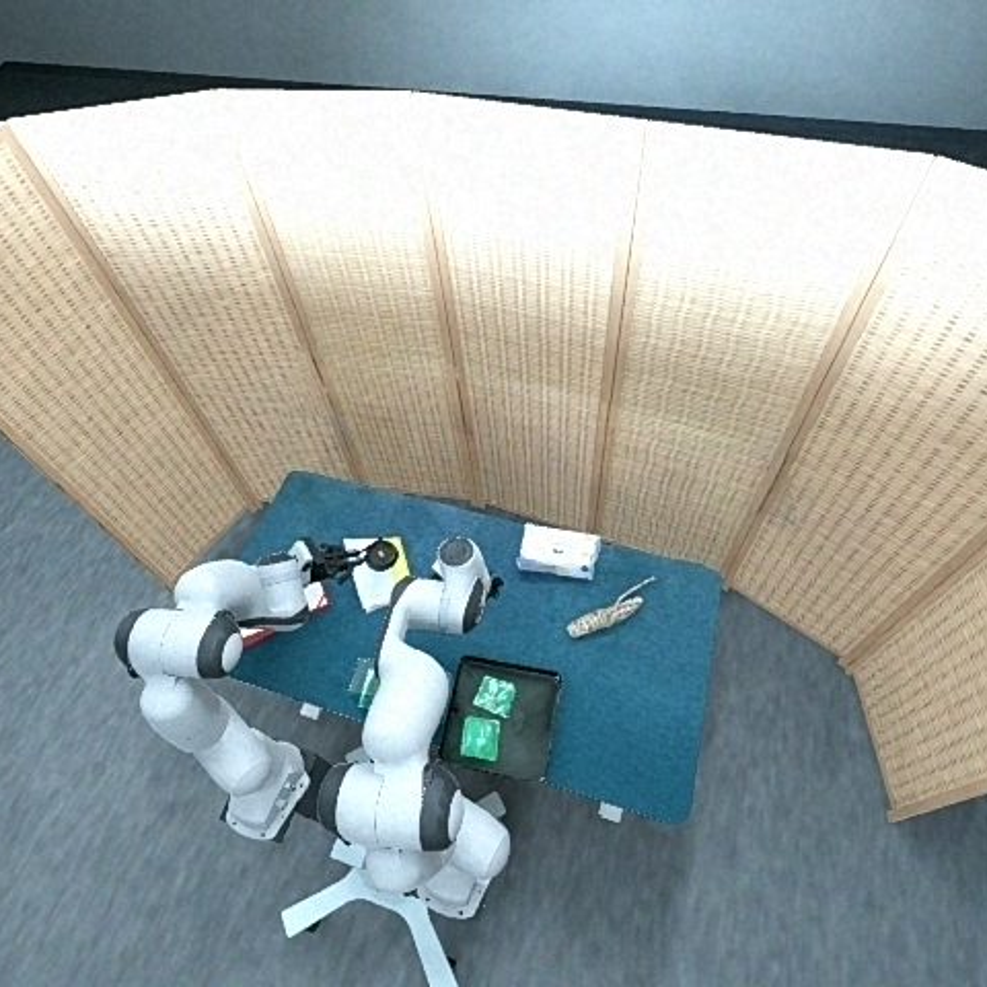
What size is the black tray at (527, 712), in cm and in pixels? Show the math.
Real size ≈ 27.2 cm
Edge pixels: (490, 772), (512, 664)
Size in the image = √((512 - 490)² + (772 - 664)²) = 110 px
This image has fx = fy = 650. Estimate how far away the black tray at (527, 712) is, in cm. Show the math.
Distance from the camera = focal length × real size / size in the image = 650 × 27.2 / 110 = 160.7 cm
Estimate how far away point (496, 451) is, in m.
2.446
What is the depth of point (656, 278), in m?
1.555
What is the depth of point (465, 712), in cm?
166.8
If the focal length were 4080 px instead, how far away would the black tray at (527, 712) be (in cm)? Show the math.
Distance from the camera = focal length × real size / size in the image = 4080 × 27.2 / 110 = 1008.9 cm
